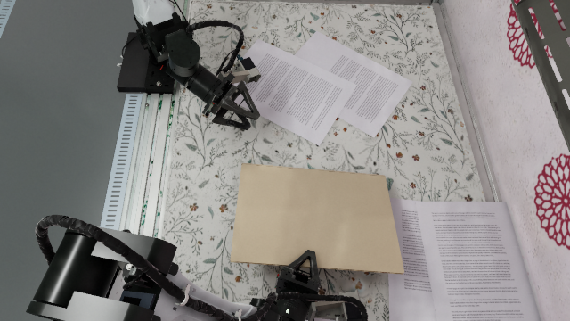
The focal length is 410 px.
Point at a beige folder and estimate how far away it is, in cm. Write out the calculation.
Pixel: (344, 211)
Edges: (236, 212), (394, 223)
Size in pixels = √((394 − 236)² + (223 − 212)²) = 158 px
Real size ≈ 30.9 cm
Depth = focal length × real size / size in pixels = 410 × 30.9 / 158 = 80.2 cm
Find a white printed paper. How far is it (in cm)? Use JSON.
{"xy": [485, 242], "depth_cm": 87.5}
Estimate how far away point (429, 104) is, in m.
1.044
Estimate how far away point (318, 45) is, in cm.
111.7
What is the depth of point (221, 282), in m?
0.812
